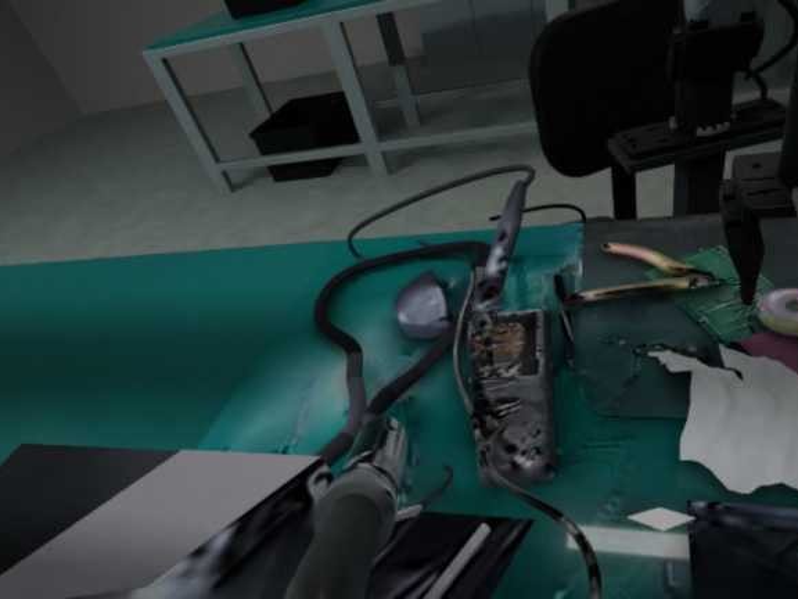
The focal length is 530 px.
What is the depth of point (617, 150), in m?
0.665
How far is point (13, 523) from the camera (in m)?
0.246
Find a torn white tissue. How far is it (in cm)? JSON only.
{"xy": [775, 409], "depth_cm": 33.1}
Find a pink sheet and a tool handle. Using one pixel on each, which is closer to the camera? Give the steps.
Pink sheet: pixel (770, 344), depth ≈ 38.6 cm
Tool handle: pixel (367, 510), depth ≈ 19.1 cm
Depths: 19.1 < 38.6
Closer: tool handle
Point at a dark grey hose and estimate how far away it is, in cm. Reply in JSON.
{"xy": [363, 411], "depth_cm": 40.2}
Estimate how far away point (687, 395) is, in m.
0.370
